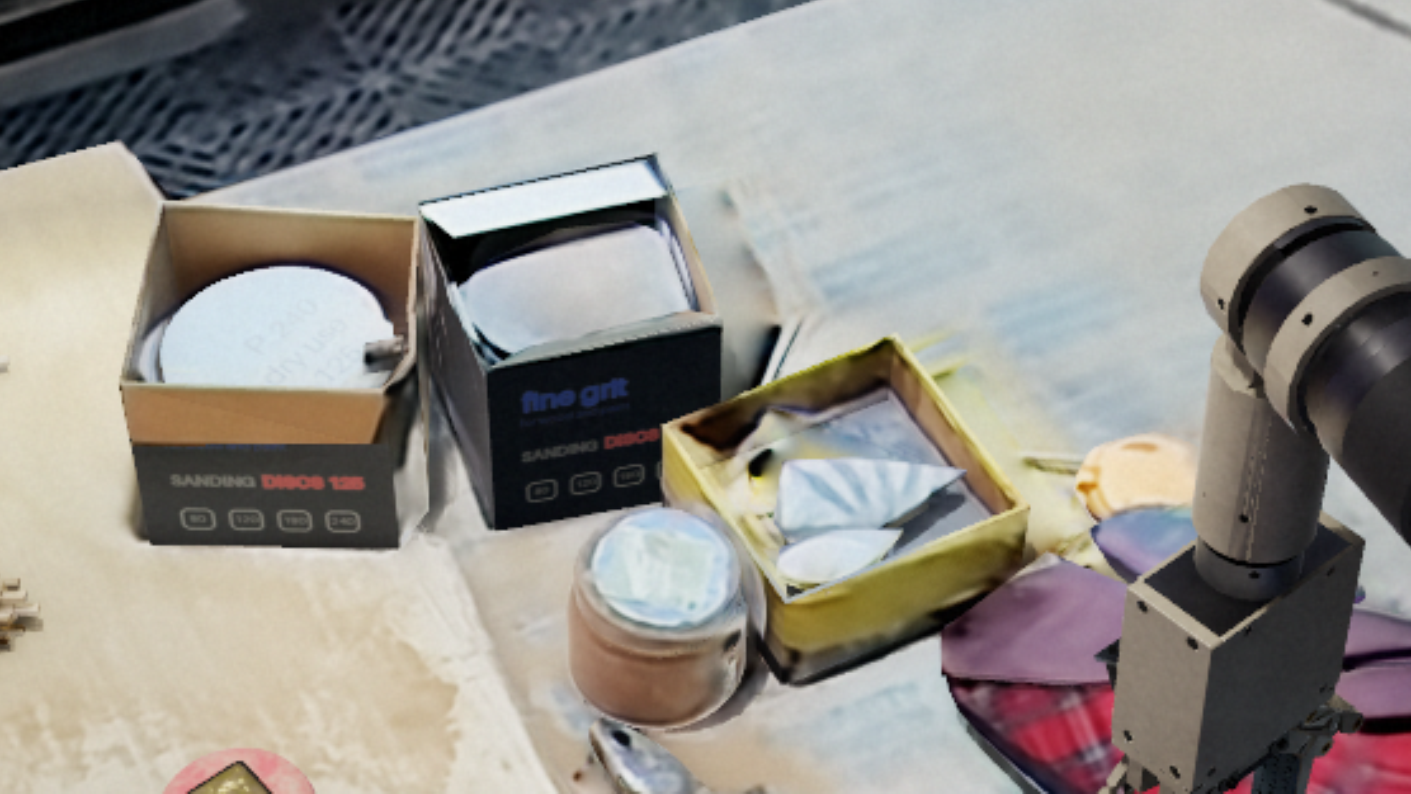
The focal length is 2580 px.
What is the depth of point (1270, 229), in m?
0.80
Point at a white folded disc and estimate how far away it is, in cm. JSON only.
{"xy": [831, 551], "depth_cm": 123.4}
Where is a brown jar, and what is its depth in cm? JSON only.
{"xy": [661, 681], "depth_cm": 120.2}
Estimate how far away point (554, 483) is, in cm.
130.4
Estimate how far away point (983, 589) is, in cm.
128.2
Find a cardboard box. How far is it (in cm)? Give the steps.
Location: (308, 445)
Edges: (271, 547), (279, 208)
Apparent size = sqrt((279 - 271)^2 + (547 - 208)^2) = 339 px
Physical size: about 17.2 cm
Distance from the camera = focal length * physical size / apparent size = 2580 * 17.2 / 339 = 130.9 cm
